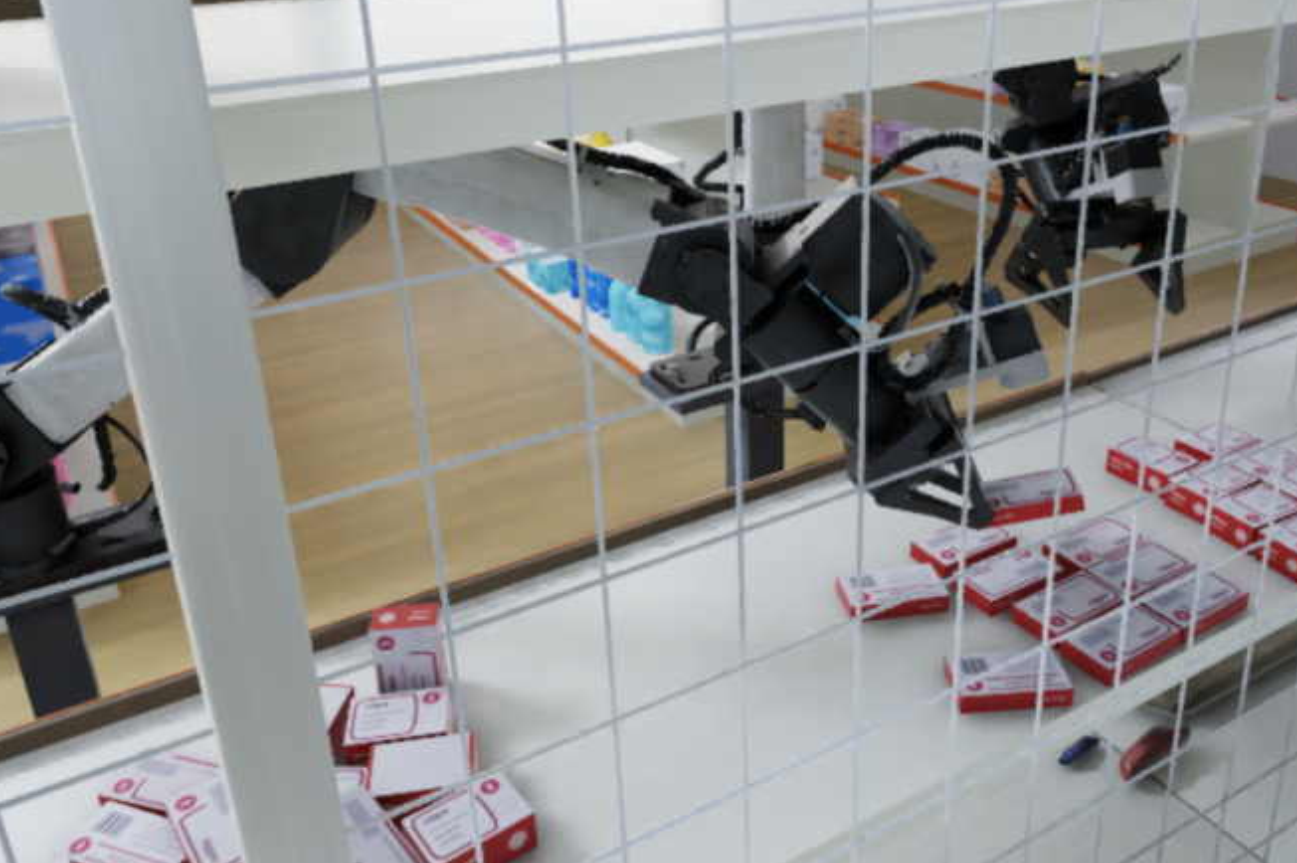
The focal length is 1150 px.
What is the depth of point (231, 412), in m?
0.318
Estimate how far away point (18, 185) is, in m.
0.316
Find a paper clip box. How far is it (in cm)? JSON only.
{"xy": [430, 706], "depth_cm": 64.2}
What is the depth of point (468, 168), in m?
0.672
